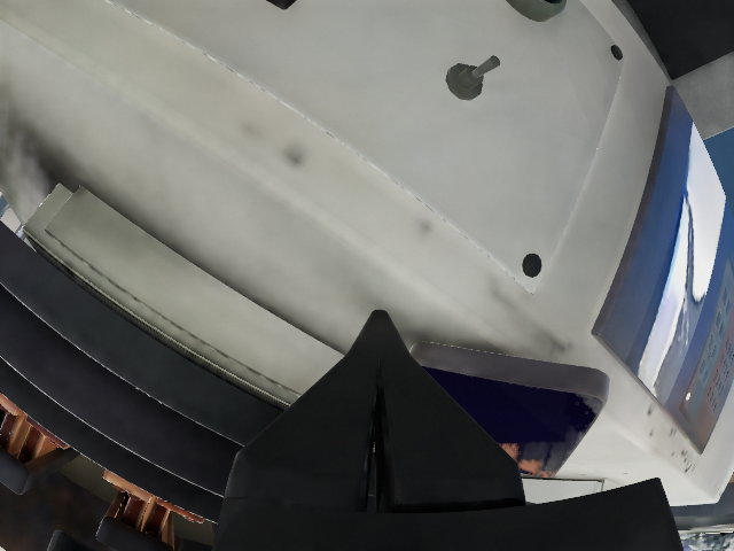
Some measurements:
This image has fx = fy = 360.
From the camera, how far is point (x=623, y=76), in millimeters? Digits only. 120
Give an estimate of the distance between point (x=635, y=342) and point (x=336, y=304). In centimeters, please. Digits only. 12.8
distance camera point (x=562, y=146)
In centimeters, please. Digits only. 10.8
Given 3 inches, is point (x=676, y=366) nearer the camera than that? Nope.
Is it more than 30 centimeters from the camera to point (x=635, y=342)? Nope.
